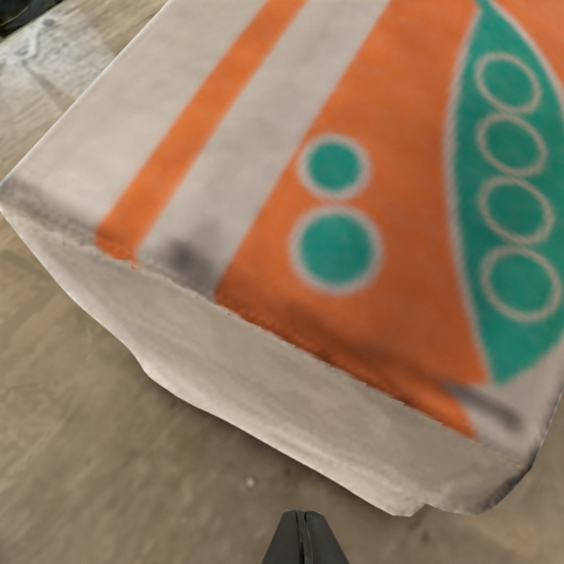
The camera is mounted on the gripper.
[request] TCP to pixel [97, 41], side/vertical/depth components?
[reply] Go 90 mm left, 105 mm up and 194 mm forward.
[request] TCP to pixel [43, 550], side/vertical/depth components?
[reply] Go 70 mm left, 46 mm down and 44 mm forward.
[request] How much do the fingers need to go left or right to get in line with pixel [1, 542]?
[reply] 83 mm left to line up with pixel [1, 542].
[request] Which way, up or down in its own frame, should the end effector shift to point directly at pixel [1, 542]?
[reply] In the gripper frame, the vertical direction toward pixel [1, 542] is down.
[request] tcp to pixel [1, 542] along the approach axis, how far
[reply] About 46 mm, forward only.
